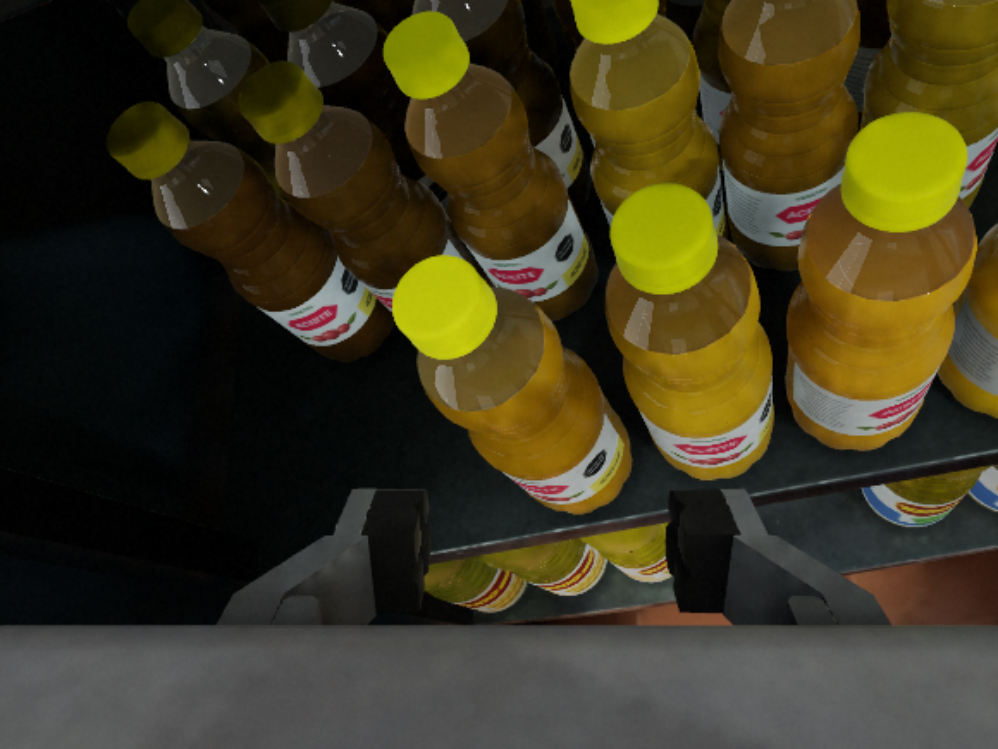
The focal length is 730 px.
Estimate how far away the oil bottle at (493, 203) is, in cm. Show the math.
True size ≈ 6.1 cm
Edge pixels: (452, 227), (557, 167)
Size in pixels = √((557 - 452)² + (227 - 167)²) = 121 px
Distance from the camera = focal length × true size / size in pixels = 730 × 6.1 / 121 = 36.8 cm
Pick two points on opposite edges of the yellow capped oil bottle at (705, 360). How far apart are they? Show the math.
True size ≈ 6.0 cm
Edge pixels: (626, 382), (769, 344)
Size in pixels = √((769 - 626)² + (382 - 344)²) = 148 px
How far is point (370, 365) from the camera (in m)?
0.474
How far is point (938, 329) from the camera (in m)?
0.273
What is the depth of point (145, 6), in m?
0.358
